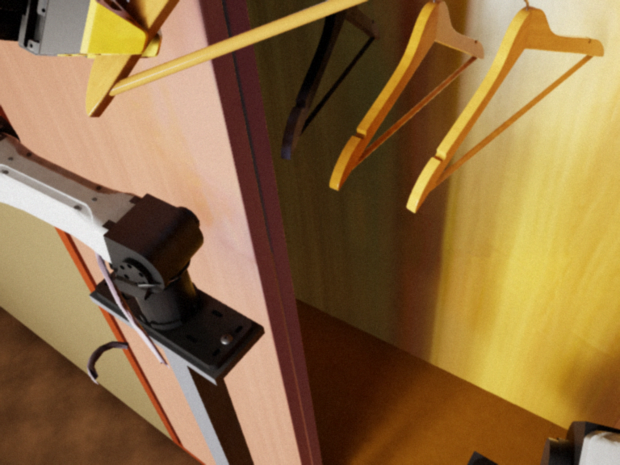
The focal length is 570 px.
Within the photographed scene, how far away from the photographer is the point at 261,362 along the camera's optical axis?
3.422 ft

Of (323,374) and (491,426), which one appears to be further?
(323,374)

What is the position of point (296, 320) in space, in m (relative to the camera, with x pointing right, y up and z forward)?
(-0.023, -0.153, 1.002)

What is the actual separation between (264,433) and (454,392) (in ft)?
2.041

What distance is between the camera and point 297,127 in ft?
2.497

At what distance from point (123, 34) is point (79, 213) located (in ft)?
0.802

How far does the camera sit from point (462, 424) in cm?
158.1

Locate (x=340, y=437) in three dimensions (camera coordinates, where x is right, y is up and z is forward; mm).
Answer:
(84, -568, 1583)

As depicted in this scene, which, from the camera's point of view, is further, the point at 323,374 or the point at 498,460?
the point at 323,374

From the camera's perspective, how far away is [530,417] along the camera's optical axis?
62.10 inches

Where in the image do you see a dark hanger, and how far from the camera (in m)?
(362, 22), 0.937 m

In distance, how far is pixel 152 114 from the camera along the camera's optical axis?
733mm

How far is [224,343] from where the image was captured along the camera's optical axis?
61.2 centimetres

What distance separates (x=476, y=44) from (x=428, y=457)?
108.3 centimetres

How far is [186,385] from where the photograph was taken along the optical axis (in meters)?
0.753

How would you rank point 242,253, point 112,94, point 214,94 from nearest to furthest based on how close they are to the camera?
point 112,94 → point 214,94 → point 242,253

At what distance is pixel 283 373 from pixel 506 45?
64.7cm

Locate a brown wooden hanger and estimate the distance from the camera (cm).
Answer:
(119,67), 39.6 cm

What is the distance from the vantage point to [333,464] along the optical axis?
153.2 cm
